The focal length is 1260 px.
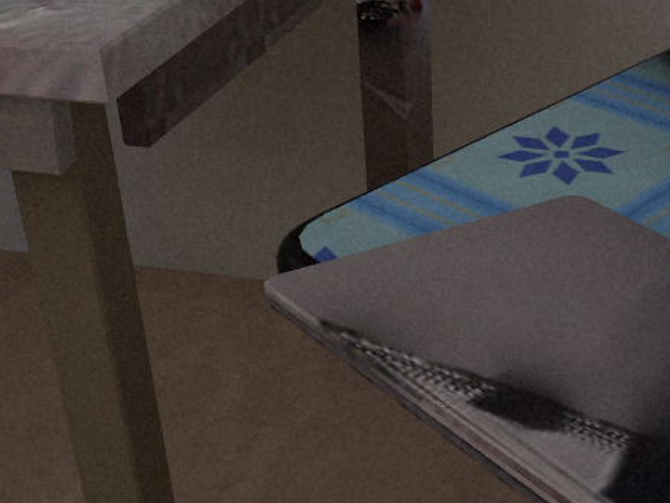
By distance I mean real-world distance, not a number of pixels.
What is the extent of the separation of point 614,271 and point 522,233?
0.065 m

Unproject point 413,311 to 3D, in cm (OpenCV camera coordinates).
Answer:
(4.2, 3.2, 67.7)

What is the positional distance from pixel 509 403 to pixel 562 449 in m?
0.041

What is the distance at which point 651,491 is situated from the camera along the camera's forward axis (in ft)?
1.795

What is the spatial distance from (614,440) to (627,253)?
0.162m

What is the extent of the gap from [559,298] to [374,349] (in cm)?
10.8

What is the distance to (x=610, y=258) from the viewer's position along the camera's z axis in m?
0.707

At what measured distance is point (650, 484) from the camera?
551mm

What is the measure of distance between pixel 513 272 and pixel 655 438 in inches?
6.05

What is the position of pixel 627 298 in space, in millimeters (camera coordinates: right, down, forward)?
(159, 25, 672)

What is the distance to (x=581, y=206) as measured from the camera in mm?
758

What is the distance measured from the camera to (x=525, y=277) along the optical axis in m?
0.697

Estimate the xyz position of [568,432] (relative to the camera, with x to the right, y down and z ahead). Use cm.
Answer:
(10.9, 8.5, 58.4)

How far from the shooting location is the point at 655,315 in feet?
2.155

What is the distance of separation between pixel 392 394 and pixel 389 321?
0.157 ft

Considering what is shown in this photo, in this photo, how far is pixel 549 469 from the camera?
56.4cm

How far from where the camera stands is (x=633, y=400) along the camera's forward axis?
60.0 cm

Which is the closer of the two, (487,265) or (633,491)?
(633,491)

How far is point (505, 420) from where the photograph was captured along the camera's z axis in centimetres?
59.5
